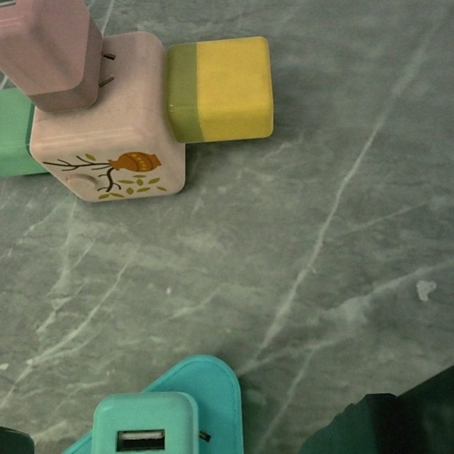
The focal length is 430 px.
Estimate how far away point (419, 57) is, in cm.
23.0
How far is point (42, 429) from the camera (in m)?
0.195
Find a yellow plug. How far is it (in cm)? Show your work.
Location: (199, 77)
Edges: (166, 94), (271, 86)
Span in the image = √((271 - 166)² + (94 - 86)²) = 105 px
Real span ≈ 4.5 cm
Depth = focal length × real span / span in the image = 430 × 4.5 / 105 = 18.4 cm
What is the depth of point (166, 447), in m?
0.111
